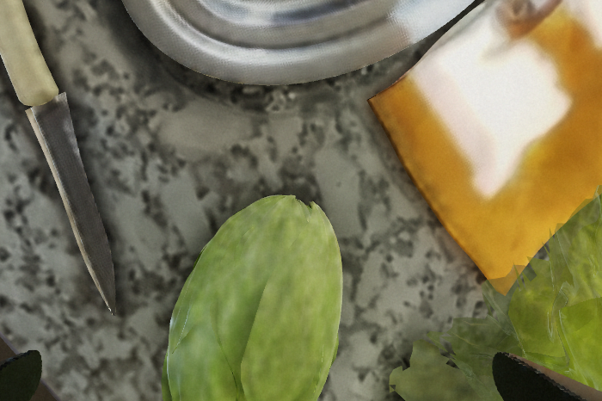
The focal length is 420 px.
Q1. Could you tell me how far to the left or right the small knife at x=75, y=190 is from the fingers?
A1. 3.4 in to the left.

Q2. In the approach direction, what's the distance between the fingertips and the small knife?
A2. 3.9 in.

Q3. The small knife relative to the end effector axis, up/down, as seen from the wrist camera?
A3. 0.7 in up.

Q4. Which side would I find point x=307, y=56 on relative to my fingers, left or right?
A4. Right.

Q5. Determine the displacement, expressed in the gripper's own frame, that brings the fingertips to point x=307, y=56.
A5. 0.6 in to the right, then 3.0 in up, then 4.2 in forward.

